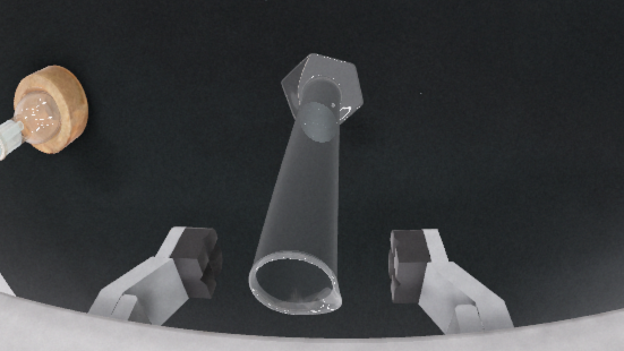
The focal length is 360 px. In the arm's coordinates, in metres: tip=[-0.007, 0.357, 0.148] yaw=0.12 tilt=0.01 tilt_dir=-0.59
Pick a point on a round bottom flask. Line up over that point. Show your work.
Round bottom flask: at (28, 117)
Where the gripper would land: (320, 116)
Error right in the picture ≈ -0.248 m
Error up in the picture ≈ 0.016 m
Picture right, in the arm's axes = (cos(yaw), sin(yaw)) = (cos(0.12), sin(0.12)) = (0.993, 0.120)
Picture up, in the arm's axes = (-sin(yaw), cos(yaw)) = (-0.120, 0.993)
Move = error right × picture right + error up × picture up = -0.248 × (0.993, 0.120) + 0.016 × (-0.120, 0.993) = (-0.248, -0.014) m
Goal = tip + move = (-0.007, 0.357) + (-0.248, -0.014) = (-0.255, 0.343) m
Length of the move = √((-0.248)² + (-0.014)²) = 0.248 m
Lined up before the move (within 0.02 m)? 0.248 ≥ 0.02, so no
